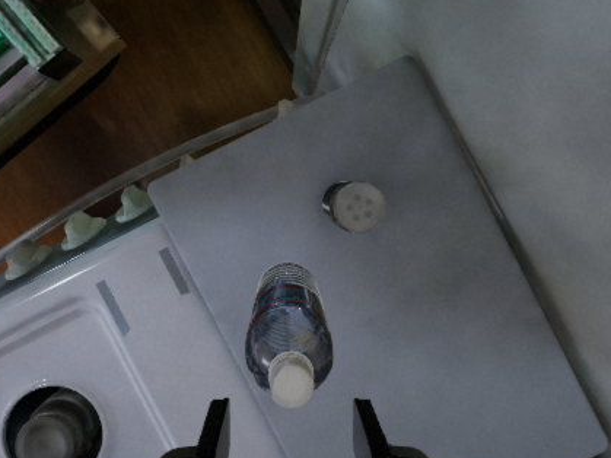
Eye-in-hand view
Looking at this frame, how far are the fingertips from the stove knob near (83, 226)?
0.372 m
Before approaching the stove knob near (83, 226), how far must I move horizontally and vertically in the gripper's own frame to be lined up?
left by 0.226 m and up by 0.045 m
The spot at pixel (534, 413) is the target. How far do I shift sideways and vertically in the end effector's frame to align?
right by 0.244 m and down by 0.133 m
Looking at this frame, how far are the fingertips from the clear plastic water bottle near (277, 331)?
0.068 m
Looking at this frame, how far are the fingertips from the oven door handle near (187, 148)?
0.434 m
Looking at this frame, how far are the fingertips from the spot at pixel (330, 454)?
0.293 m
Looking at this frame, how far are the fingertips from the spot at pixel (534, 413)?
0.364 m
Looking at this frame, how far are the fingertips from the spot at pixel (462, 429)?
0.327 m
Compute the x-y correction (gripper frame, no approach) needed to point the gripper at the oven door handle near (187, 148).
left by 0.132 m and up by 0.139 m
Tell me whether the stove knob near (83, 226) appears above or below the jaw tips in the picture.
above
